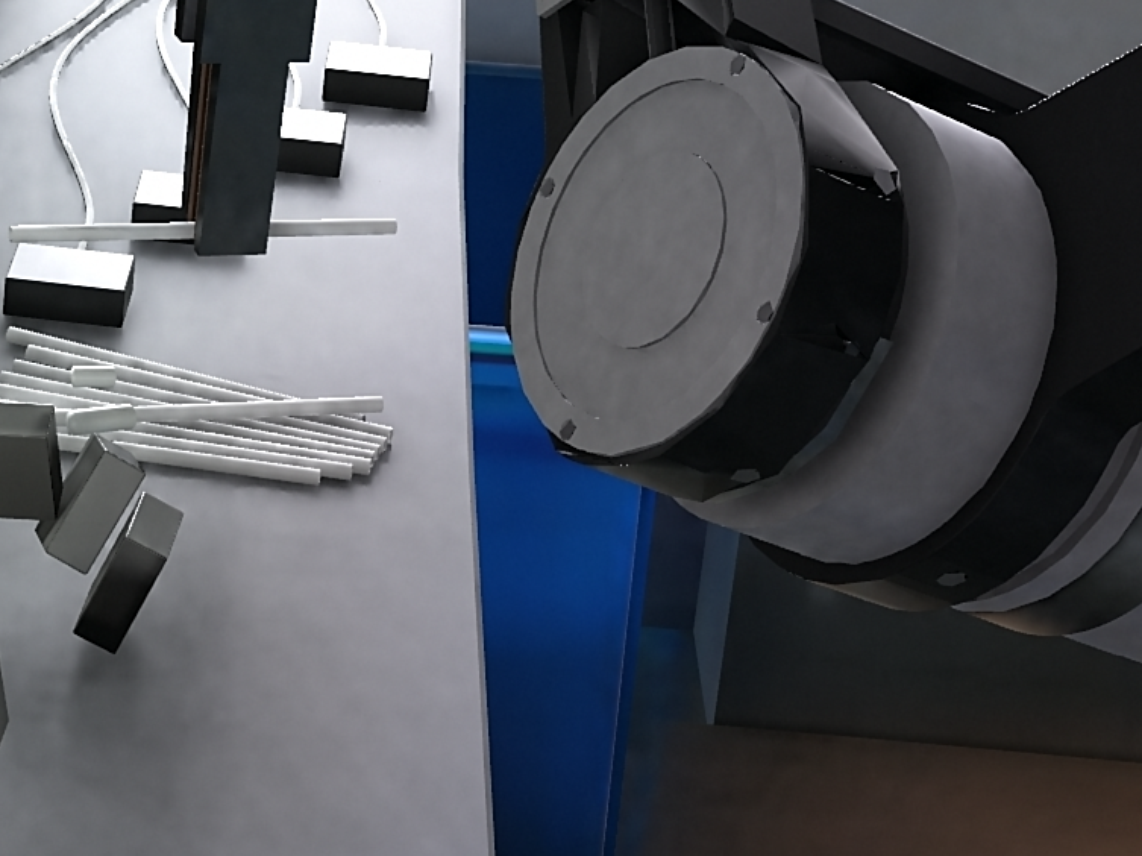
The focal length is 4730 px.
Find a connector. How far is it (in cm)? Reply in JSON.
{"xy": [345, 64], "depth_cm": 132.1}
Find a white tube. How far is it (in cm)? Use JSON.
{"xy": [53, 231], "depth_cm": 106.8}
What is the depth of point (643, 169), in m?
0.81
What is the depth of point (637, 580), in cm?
241.6
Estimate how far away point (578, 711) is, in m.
2.39
